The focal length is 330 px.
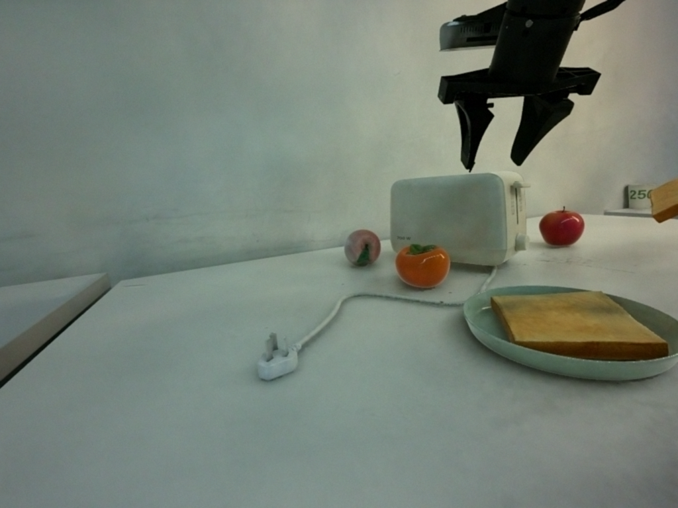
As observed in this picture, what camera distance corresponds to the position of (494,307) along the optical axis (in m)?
0.388

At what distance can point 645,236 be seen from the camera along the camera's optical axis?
0.728 metres

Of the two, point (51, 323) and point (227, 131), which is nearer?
point (51, 323)

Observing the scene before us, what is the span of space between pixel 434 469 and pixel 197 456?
0.500 ft

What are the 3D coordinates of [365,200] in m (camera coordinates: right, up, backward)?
(0.072, 0.149, -0.911)

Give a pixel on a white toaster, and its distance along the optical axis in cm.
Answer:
[496,221], 52.7 cm

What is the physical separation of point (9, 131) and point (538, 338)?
93.0cm

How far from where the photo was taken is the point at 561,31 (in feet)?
0.850

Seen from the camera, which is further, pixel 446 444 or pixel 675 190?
pixel 675 190

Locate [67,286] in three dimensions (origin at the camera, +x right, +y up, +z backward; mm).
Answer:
(-517, -61, -629)

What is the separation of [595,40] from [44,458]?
1618 millimetres

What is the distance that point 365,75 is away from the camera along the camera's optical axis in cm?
85.2

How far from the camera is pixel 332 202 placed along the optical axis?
0.880 metres

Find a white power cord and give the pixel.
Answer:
[269,368]

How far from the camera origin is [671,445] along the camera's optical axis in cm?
19.8

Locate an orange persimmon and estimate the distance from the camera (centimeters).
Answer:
(410, 265), 49.1 centimeters

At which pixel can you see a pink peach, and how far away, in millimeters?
(358,254), 648 millimeters

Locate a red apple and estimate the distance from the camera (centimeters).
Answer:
(559, 221), 67.0 centimeters

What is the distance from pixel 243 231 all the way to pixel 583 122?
47.33 inches

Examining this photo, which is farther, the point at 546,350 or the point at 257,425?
the point at 546,350

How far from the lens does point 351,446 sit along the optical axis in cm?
21.8

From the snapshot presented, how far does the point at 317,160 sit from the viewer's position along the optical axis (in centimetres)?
84.7
